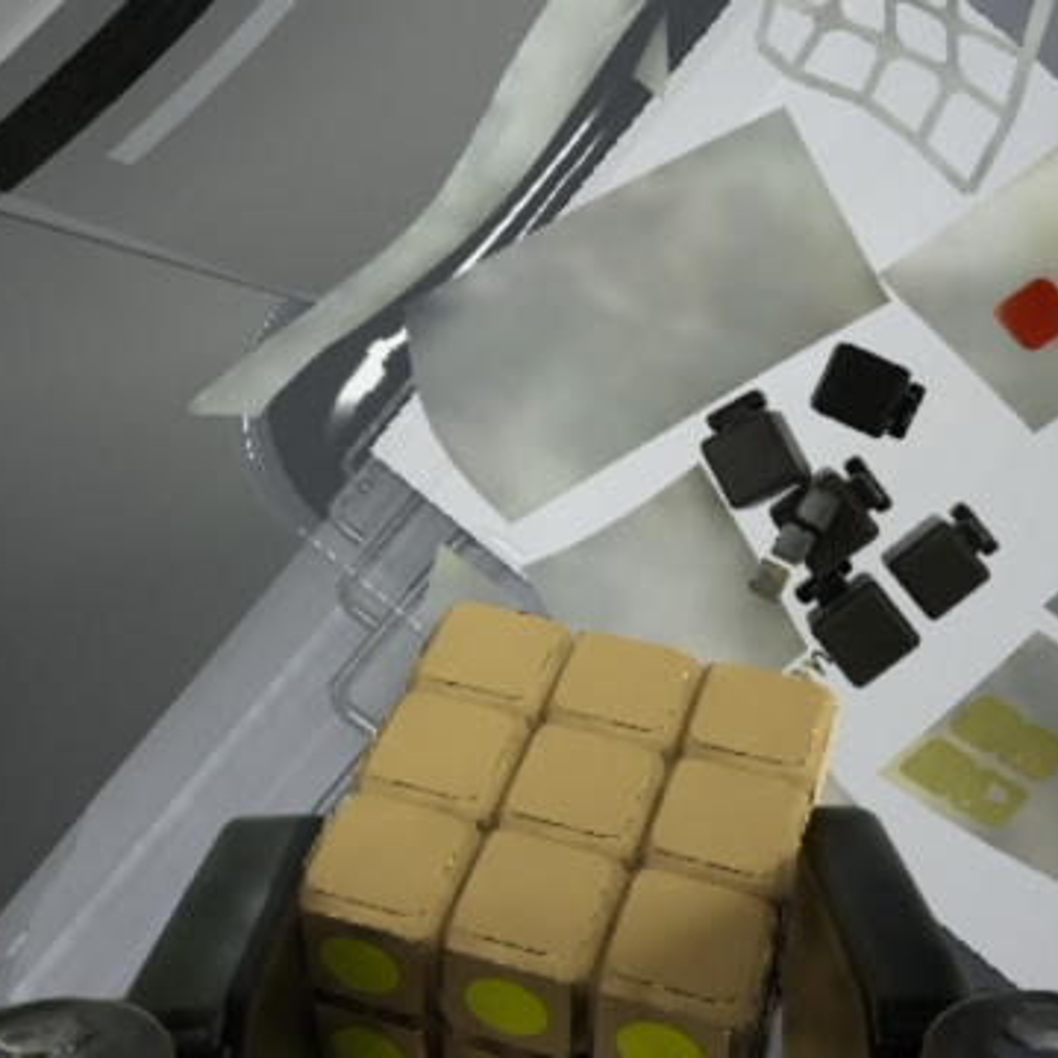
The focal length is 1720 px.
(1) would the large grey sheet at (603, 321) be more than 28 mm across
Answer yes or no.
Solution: Yes
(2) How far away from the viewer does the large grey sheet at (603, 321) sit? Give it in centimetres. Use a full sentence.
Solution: In camera coordinates, the large grey sheet at (603, 321) has a depth of 44.8 cm.
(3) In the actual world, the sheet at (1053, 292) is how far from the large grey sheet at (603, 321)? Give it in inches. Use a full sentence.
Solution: The segment joining the sheet at (1053, 292) and the large grey sheet at (603, 321) has a length of 4.5 in.
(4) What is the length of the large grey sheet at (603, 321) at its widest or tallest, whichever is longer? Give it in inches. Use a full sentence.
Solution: The span of the large grey sheet at (603, 321) along its longest direction is 4.7 in.
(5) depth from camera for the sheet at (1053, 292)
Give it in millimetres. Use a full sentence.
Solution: Along the camera's viewing axis, the sheet at (1053, 292) is 435 mm out.
